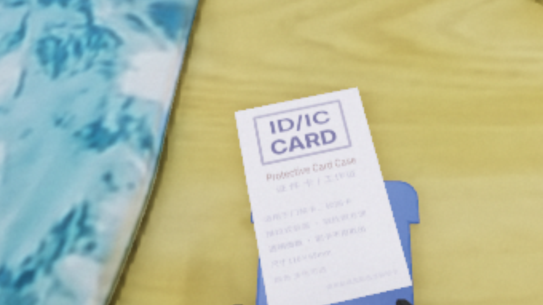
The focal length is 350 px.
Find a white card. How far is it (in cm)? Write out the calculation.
Location: (285, 146)
Edges: (295, 99), (341, 301)
Size in the image = sqrt((341 - 295)**2 + (301 - 99)**2) = 207 px
True size ~ 8.5 cm
Distance = focal length * true size / size in the image = 350 * 8.5 / 207 = 14.4 cm
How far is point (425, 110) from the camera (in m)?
0.155
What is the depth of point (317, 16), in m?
0.168
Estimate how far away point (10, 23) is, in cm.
16.2
